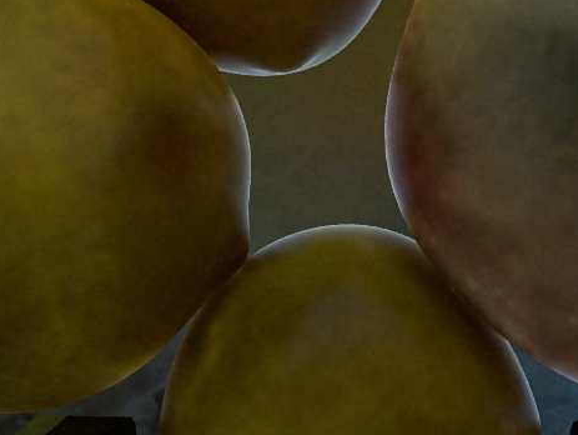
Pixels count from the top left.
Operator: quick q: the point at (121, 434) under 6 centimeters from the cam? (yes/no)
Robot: no
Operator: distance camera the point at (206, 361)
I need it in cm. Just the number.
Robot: 7.0
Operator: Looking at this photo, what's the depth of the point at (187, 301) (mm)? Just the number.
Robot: 72
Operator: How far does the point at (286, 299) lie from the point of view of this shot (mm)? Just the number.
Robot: 67
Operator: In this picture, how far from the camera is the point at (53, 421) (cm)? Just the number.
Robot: 8.6
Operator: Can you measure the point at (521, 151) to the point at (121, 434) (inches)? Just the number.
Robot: 2.9
